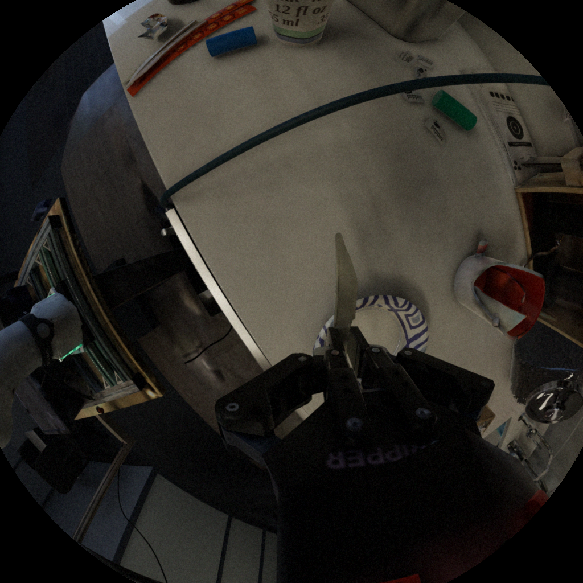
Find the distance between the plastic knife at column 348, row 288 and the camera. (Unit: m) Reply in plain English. In this image, the depth of the plastic knife at column 348, row 288 is roughly 0.151 meters.
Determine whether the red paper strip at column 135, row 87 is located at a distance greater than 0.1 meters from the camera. Yep
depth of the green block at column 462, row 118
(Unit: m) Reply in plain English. The scene depth at the green block at column 462, row 118 is 0.171 meters.
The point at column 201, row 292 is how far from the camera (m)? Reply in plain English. From the viewpoint of this photo, the point at column 201, row 292 is 1.082 meters away.
